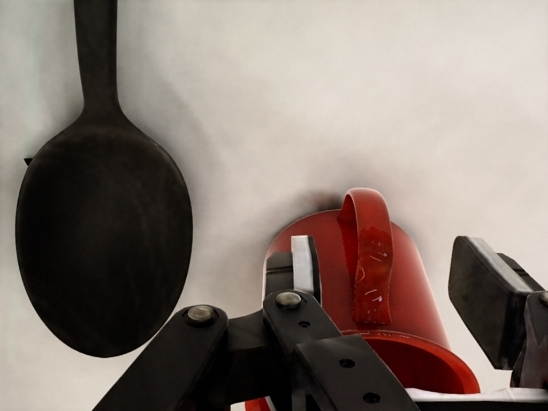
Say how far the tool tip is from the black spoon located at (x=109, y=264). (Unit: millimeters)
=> 144 mm.
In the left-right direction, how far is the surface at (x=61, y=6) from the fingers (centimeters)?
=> 11.2 cm left.
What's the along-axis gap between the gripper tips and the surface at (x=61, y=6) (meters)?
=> 0.068 m.
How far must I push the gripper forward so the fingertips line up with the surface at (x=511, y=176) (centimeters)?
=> 8.5 cm.
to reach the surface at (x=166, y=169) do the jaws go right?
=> No.
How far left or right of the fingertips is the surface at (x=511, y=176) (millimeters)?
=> 75 mm right.
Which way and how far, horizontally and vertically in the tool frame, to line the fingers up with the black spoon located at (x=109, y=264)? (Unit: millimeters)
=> 110 mm left, 41 mm down.
